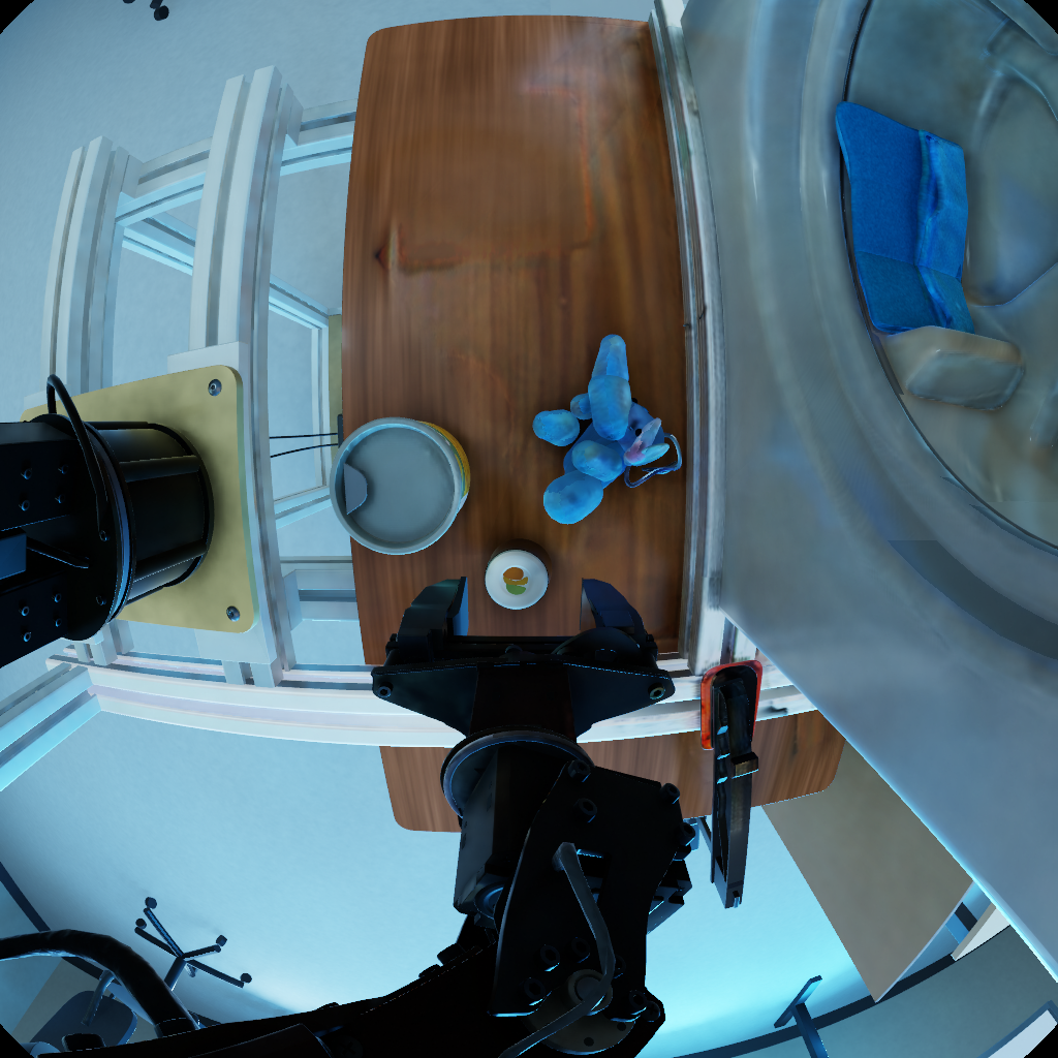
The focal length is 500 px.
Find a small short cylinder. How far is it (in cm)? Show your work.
Pixel: (510, 577)
Opposite edges: (506, 608), (529, 540)
Size in the image = sqrt((529 - 506)^2 + (608 - 540)^2) = 72 px
True size ≈ 4.1 cm
Depth = focal length * true size / size in the image = 500 * 4.1 / 72 = 28.5 cm
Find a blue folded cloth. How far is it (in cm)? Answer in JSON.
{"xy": [919, 190], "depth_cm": 14.1}
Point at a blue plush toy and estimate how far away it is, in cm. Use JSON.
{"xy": [638, 435], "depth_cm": 23.8}
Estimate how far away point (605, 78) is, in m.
0.233
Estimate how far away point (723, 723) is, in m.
0.257
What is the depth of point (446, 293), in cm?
26.3
